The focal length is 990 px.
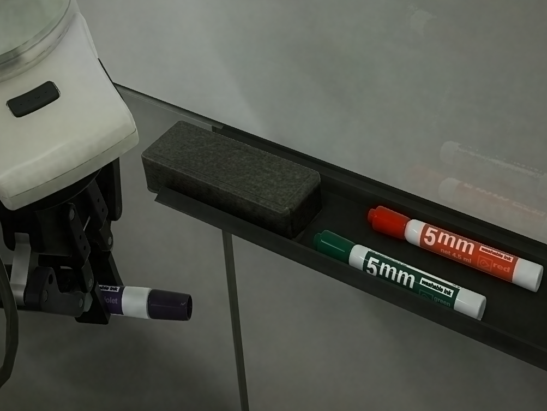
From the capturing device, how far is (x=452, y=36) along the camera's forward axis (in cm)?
57.8

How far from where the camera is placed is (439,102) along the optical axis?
2.014 ft

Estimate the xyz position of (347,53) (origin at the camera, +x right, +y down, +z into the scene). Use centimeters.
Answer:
(4.8, -9.7, 63.4)

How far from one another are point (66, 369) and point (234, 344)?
33.8 centimetres

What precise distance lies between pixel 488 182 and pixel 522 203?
25 millimetres

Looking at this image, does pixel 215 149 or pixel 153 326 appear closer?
pixel 215 149

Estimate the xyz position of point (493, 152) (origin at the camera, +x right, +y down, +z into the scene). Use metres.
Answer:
(0.136, -0.033, 0.613)

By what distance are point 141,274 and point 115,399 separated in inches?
10.40

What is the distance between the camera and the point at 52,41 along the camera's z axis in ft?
1.389

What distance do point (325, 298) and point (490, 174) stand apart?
0.731 ft

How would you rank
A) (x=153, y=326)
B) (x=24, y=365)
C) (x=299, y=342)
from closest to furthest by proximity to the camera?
(x=299, y=342)
(x=153, y=326)
(x=24, y=365)

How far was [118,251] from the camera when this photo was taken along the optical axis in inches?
37.54

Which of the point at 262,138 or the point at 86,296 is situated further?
the point at 262,138

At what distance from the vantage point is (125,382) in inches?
43.84

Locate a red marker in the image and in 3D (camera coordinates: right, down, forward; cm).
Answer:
(433, 235), at (10.5, 2.0, 64.5)

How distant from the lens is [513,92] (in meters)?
0.577

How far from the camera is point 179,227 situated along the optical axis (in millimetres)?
868

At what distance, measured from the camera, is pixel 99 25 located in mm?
765
